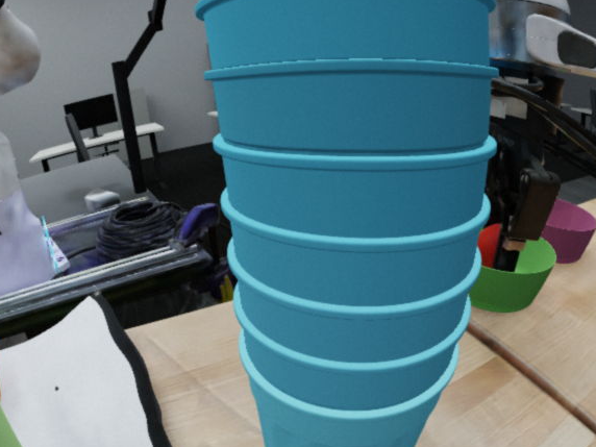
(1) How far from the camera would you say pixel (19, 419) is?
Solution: Approx. 19.8 cm
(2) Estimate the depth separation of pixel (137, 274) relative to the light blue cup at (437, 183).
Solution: Approx. 42.7 cm
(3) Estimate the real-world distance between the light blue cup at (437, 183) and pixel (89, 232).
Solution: Approx. 72.9 cm
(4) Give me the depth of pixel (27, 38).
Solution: Approx. 40.6 cm
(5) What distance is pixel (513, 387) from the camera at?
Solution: Approx. 24.5 cm
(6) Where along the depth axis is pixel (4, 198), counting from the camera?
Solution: Approx. 41.7 cm
